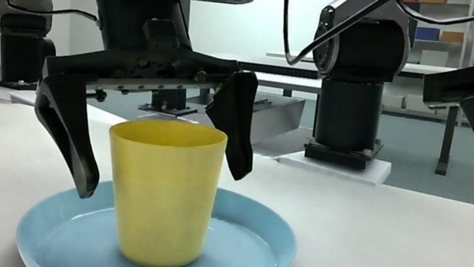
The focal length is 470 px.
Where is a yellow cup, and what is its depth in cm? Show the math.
Pixel: (176, 216)
Edges: (113, 193), (215, 193)
Size in pixels = 215 − 113 = 102 px
Real size ≈ 6.4 cm
Depth = focal length × real size ÷ size in pixels = 470 × 6.4 ÷ 102 = 29.5 cm
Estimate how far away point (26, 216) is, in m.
0.32
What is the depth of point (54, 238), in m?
0.33
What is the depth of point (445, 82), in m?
0.29
